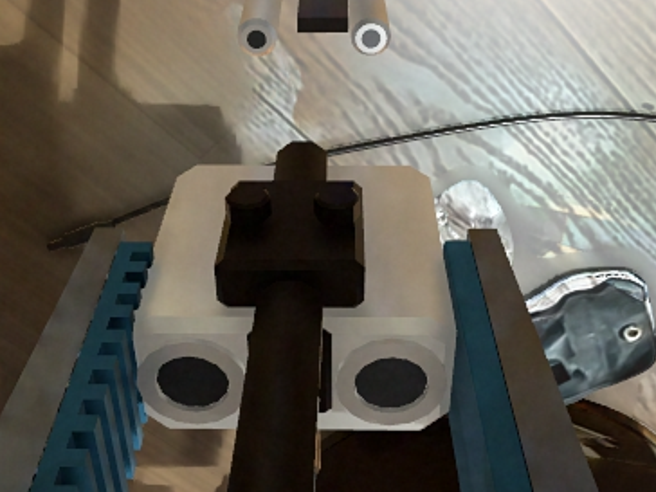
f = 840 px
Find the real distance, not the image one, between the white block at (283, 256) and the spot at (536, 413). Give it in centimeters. 3.0
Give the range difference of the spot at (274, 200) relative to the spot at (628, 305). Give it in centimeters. -42.7
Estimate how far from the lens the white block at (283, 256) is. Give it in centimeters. 8.9
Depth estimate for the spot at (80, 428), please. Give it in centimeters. 7.7
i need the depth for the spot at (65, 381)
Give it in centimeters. 8.2
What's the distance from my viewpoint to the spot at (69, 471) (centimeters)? 7.4
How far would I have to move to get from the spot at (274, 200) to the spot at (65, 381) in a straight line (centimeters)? 3.1
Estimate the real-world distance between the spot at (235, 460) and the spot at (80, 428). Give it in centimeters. 1.6
